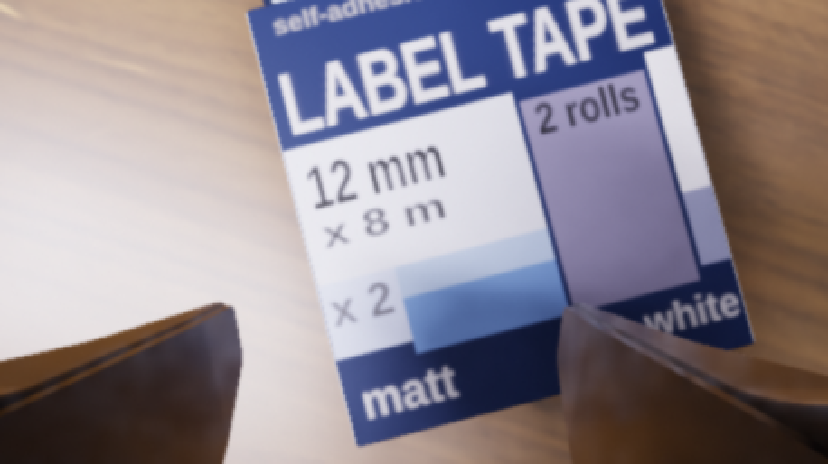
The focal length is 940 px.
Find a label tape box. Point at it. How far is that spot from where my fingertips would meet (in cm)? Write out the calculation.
Where the fingertips would meet: pixel (399, 328), depth ≈ 13.1 cm
Label tape box: pixel (442, 64), depth ≈ 17.8 cm
Forward = object depth - fingertip depth = 17.8 - 13.1 = 4.7 cm
Right of the fingertips ≈ 0.7 cm
Down from the fingertips ≈ -4.3 cm
Straight-line distance = sqrt(forward^2 + right^2 + down^2) = sqrt(4.7^2 + 0.7^2 + (-4.3)^2) = 6.4 cm
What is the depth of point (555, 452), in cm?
21.1
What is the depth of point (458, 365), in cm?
17.6
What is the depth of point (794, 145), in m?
0.214
